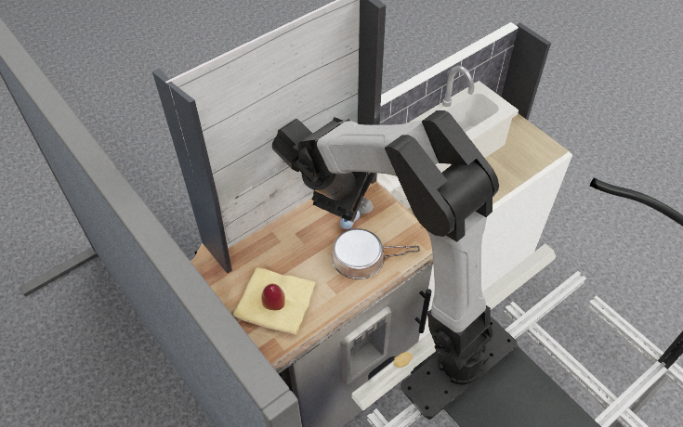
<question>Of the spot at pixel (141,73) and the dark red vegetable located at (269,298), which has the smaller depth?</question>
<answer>the dark red vegetable located at (269,298)</answer>
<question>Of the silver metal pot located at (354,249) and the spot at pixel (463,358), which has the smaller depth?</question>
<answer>the spot at pixel (463,358)</answer>
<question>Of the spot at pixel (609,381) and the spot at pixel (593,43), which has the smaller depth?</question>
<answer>the spot at pixel (609,381)</answer>
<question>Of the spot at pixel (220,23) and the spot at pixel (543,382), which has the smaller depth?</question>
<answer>the spot at pixel (543,382)</answer>
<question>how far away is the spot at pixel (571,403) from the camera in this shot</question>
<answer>about 1.05 m</answer>
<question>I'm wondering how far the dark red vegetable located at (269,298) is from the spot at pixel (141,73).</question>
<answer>about 1.58 m</answer>
